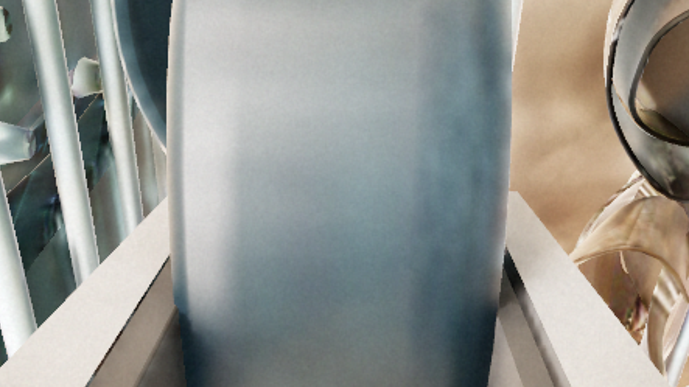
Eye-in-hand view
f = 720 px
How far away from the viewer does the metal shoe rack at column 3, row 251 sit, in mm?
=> approx. 216 millimeters
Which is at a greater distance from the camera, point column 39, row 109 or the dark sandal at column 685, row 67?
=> the dark sandal at column 685, row 67
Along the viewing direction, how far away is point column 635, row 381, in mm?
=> approx. 45 millimeters
